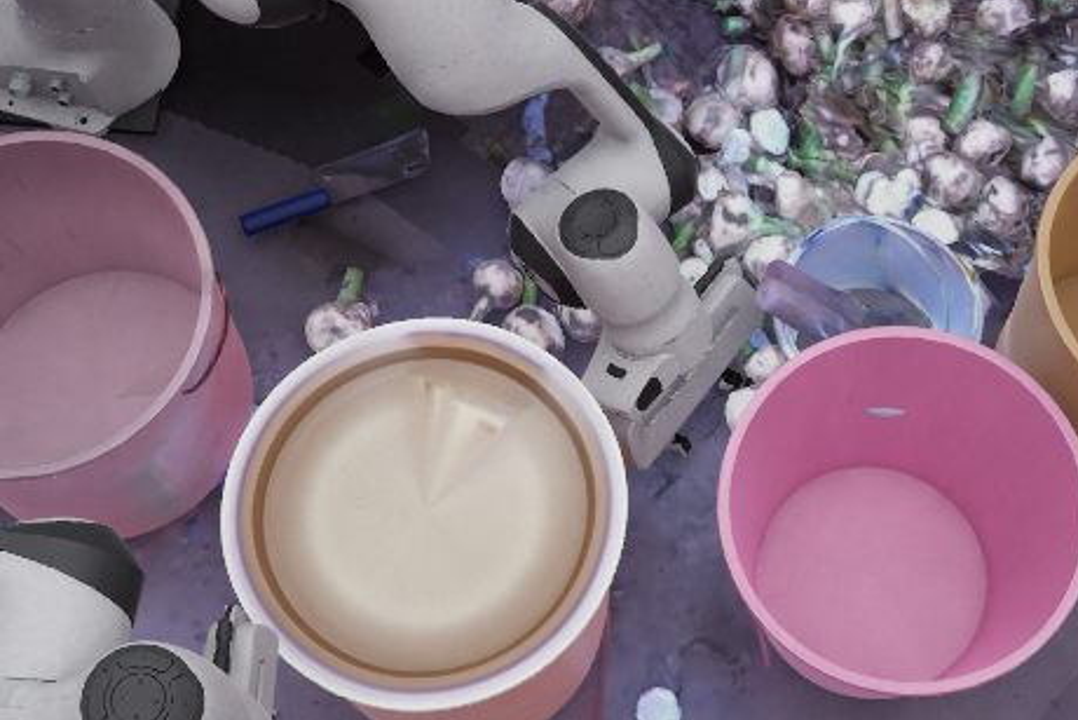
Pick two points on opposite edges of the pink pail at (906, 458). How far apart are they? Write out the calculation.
True size ≈ 30.4 cm
Edges: (906, 326), (906, 696)
Size in pixels = 696 − 326 = 370 px
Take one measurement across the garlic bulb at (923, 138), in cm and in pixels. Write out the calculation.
True size ≈ 4.4 cm
Edges: (923, 115), (923, 161)
Size in pixels = 161 − 115 = 46 px
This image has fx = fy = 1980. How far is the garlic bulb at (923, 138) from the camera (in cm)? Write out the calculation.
Depth = focal length × true size / size in pixels = 1980 × 4.4 / 46 = 189.4 cm
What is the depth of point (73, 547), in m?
1.244
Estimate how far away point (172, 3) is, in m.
2.033
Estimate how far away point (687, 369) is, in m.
1.744
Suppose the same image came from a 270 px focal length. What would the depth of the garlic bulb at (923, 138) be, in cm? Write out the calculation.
Depth = focal length × true size / size in pixels = 270 × 4.4 / 46 = 25.8 cm
